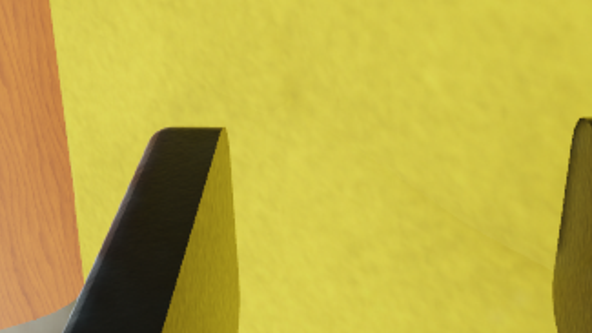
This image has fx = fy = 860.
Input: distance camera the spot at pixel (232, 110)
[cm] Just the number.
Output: 18
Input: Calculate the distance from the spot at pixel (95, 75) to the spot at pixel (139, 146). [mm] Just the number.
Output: 21
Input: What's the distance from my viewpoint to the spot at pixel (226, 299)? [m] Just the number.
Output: 0.08
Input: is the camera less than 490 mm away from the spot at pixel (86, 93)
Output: Yep
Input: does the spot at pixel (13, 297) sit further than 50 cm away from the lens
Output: Nope
